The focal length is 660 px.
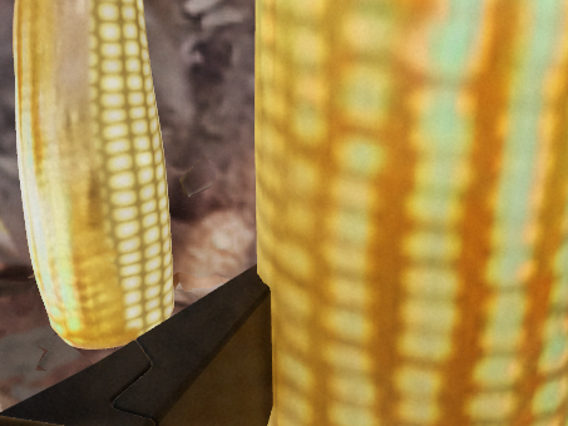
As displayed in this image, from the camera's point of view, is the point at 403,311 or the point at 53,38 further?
the point at 53,38

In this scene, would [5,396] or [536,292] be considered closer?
[536,292]

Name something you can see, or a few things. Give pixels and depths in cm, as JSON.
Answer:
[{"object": "bare yellow ear", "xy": [87, 88], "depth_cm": 25.2}]

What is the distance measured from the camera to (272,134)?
0.088 m

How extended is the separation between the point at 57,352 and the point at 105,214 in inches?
4.09

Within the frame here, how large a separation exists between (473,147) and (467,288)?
1.8cm

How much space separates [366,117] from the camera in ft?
0.248

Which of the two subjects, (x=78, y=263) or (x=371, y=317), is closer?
(x=371, y=317)

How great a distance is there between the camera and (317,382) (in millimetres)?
90

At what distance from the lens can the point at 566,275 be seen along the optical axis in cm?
8.1

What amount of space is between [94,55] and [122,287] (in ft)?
0.293

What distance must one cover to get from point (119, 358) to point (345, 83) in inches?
1.55

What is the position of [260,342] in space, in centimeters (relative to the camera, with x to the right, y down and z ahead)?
(-0.3, 1.8, 9.1)

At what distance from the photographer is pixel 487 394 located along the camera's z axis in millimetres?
83

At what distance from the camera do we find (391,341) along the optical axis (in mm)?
83

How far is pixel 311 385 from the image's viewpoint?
9.1 centimetres

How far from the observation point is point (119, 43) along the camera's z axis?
0.837ft

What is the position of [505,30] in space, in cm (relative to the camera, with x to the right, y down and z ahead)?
(2.3, -1.9, 6.8)
